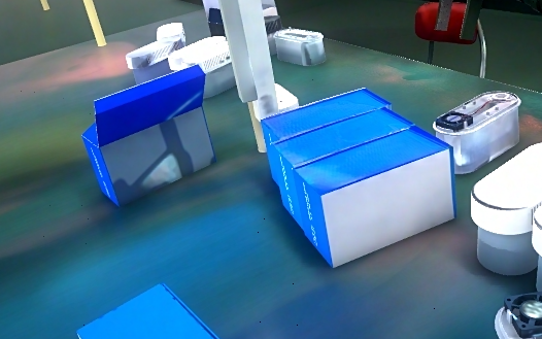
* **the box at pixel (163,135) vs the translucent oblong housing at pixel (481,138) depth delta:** 12.2 cm
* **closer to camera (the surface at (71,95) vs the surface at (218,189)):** the surface at (218,189)
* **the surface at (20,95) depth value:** 157.0 cm
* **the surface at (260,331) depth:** 59.8 cm
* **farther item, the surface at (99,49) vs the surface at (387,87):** the surface at (99,49)
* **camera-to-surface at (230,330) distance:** 60.8 cm
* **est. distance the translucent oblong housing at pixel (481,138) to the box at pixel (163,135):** 48.3 cm
